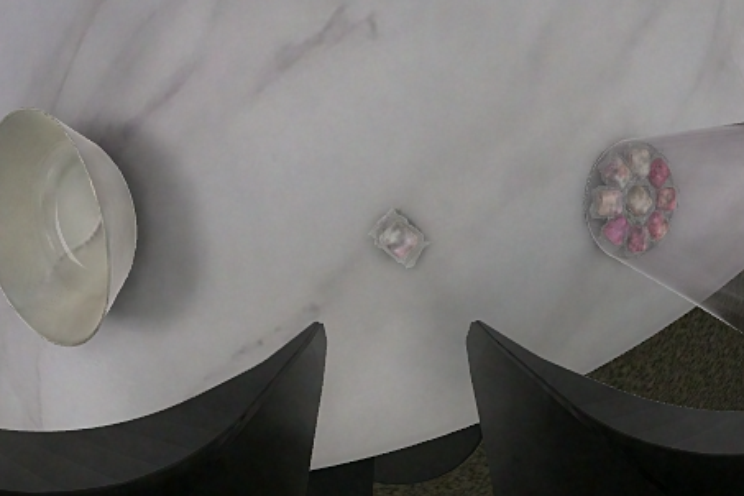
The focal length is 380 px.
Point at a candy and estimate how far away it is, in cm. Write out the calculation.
Position in the image: (398, 240)
Edges: (377, 221), (420, 254)
Span in pixels = sqrt((420 - 377)^2 + (254 - 221)^2) = 54 px
Physical span: about 2.5 cm
Depth = focal length * physical span / span in pixels = 380 * 2.5 / 54 = 17.6 cm
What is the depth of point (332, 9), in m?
0.166
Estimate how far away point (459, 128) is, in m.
0.173
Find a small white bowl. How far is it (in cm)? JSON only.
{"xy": [64, 222], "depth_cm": 17.7}
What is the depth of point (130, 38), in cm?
16.7
